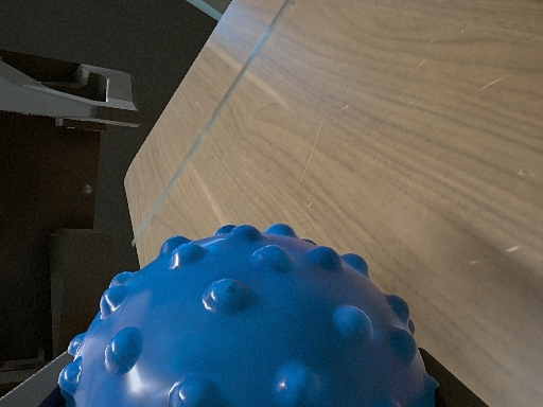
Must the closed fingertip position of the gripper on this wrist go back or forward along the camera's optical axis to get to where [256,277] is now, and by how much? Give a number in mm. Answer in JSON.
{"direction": "back", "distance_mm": 28}

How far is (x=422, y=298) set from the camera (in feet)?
0.90

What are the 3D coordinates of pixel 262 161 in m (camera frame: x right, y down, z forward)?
(-0.007, -0.033, 0.492)

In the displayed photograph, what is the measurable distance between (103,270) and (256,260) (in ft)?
0.57

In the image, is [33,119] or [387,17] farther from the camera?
[387,17]

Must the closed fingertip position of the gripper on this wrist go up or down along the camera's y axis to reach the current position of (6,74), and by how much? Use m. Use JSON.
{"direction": "up", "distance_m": 0.069}

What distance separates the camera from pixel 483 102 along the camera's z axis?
0.997ft

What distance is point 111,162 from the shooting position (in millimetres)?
2031

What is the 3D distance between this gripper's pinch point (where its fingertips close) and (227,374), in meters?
0.04

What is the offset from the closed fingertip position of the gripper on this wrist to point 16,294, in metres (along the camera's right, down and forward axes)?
(-0.099, 0.006, 0.135)

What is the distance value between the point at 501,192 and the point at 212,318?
0.702 ft

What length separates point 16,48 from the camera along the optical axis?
1815 mm

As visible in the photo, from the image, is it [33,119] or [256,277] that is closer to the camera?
[256,277]

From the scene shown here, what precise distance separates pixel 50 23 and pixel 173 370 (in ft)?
6.37

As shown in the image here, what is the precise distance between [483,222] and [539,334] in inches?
2.40

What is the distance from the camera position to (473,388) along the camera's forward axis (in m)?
0.23

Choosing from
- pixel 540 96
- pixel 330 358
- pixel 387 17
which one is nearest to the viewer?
pixel 330 358

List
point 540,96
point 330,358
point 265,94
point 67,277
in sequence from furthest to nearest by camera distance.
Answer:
point 265,94
point 540,96
point 67,277
point 330,358

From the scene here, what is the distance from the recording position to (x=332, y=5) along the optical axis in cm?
52.4

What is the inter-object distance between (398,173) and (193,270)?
10.20 inches

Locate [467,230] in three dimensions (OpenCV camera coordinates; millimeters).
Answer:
(86, 12, 272)

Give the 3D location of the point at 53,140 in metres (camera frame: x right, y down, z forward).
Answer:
(-0.089, -0.026, 0.253)

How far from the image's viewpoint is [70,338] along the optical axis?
0.24 metres

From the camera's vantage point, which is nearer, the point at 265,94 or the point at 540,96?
the point at 540,96

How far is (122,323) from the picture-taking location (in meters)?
0.09

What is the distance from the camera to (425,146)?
1.067 ft

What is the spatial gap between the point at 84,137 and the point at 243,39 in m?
0.46
